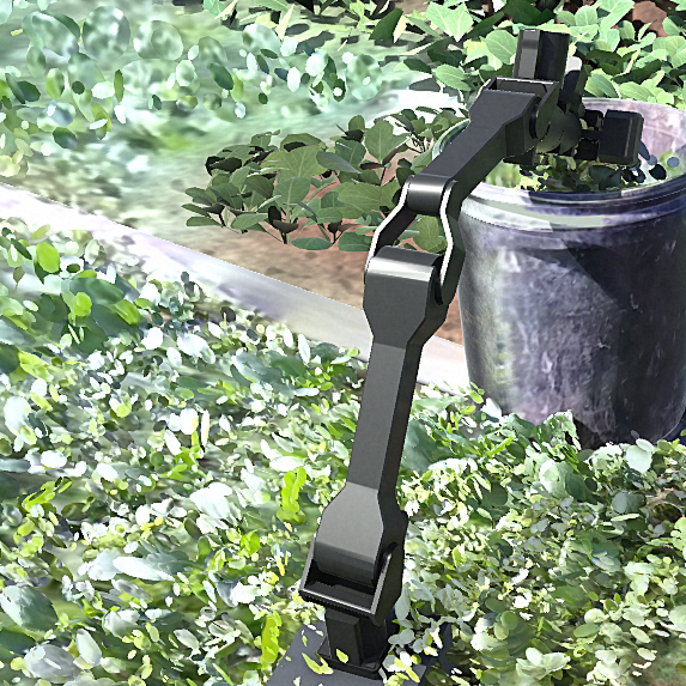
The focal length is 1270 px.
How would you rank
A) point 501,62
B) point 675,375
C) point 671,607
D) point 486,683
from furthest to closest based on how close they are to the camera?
point 501,62, point 675,375, point 671,607, point 486,683

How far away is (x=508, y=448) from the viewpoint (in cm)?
146.5

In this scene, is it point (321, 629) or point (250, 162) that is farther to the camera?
point (250, 162)

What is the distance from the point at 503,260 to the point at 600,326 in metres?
0.137

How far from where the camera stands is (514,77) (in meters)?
1.389

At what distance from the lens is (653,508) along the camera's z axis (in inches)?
59.77

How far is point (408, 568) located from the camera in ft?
4.396

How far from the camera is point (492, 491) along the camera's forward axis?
1.405 meters

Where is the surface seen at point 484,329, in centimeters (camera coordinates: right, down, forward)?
(17.5, -1.6, 157.0)

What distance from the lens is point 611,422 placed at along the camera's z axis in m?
1.565

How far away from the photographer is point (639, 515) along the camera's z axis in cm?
139.5

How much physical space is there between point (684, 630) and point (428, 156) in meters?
1.237

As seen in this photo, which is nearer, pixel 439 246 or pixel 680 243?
pixel 680 243

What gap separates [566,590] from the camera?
52.19 inches

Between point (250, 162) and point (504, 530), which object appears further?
point (250, 162)

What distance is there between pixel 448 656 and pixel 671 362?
51.7cm

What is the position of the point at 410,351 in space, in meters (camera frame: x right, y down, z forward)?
(0.063, 0.008, 1.191)

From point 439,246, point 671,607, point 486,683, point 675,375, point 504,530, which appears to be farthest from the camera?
point 439,246

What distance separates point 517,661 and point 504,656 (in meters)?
0.015

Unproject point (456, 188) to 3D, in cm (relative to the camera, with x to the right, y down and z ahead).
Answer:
(10.8, -14.7, 120.2)

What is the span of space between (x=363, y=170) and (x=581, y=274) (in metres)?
0.891

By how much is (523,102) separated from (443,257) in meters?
0.226

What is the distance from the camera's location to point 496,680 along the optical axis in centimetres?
119.6
